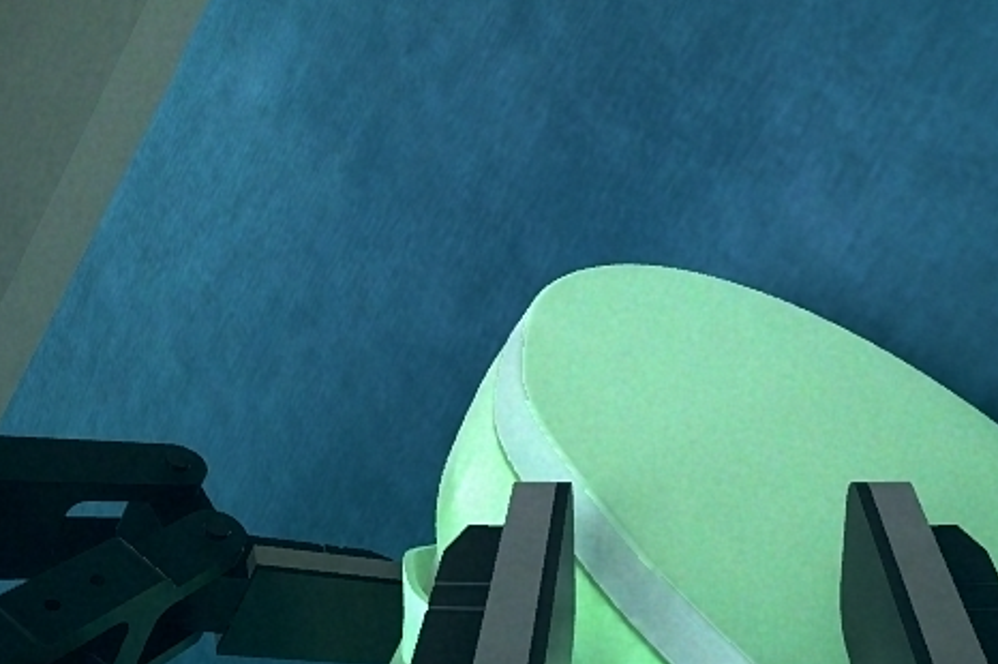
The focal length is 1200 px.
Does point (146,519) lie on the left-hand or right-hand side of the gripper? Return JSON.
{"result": "left"}
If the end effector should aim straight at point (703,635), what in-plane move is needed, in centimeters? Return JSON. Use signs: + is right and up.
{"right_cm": 0.0, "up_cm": -1.4}
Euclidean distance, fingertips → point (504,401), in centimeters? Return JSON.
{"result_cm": 5.6}
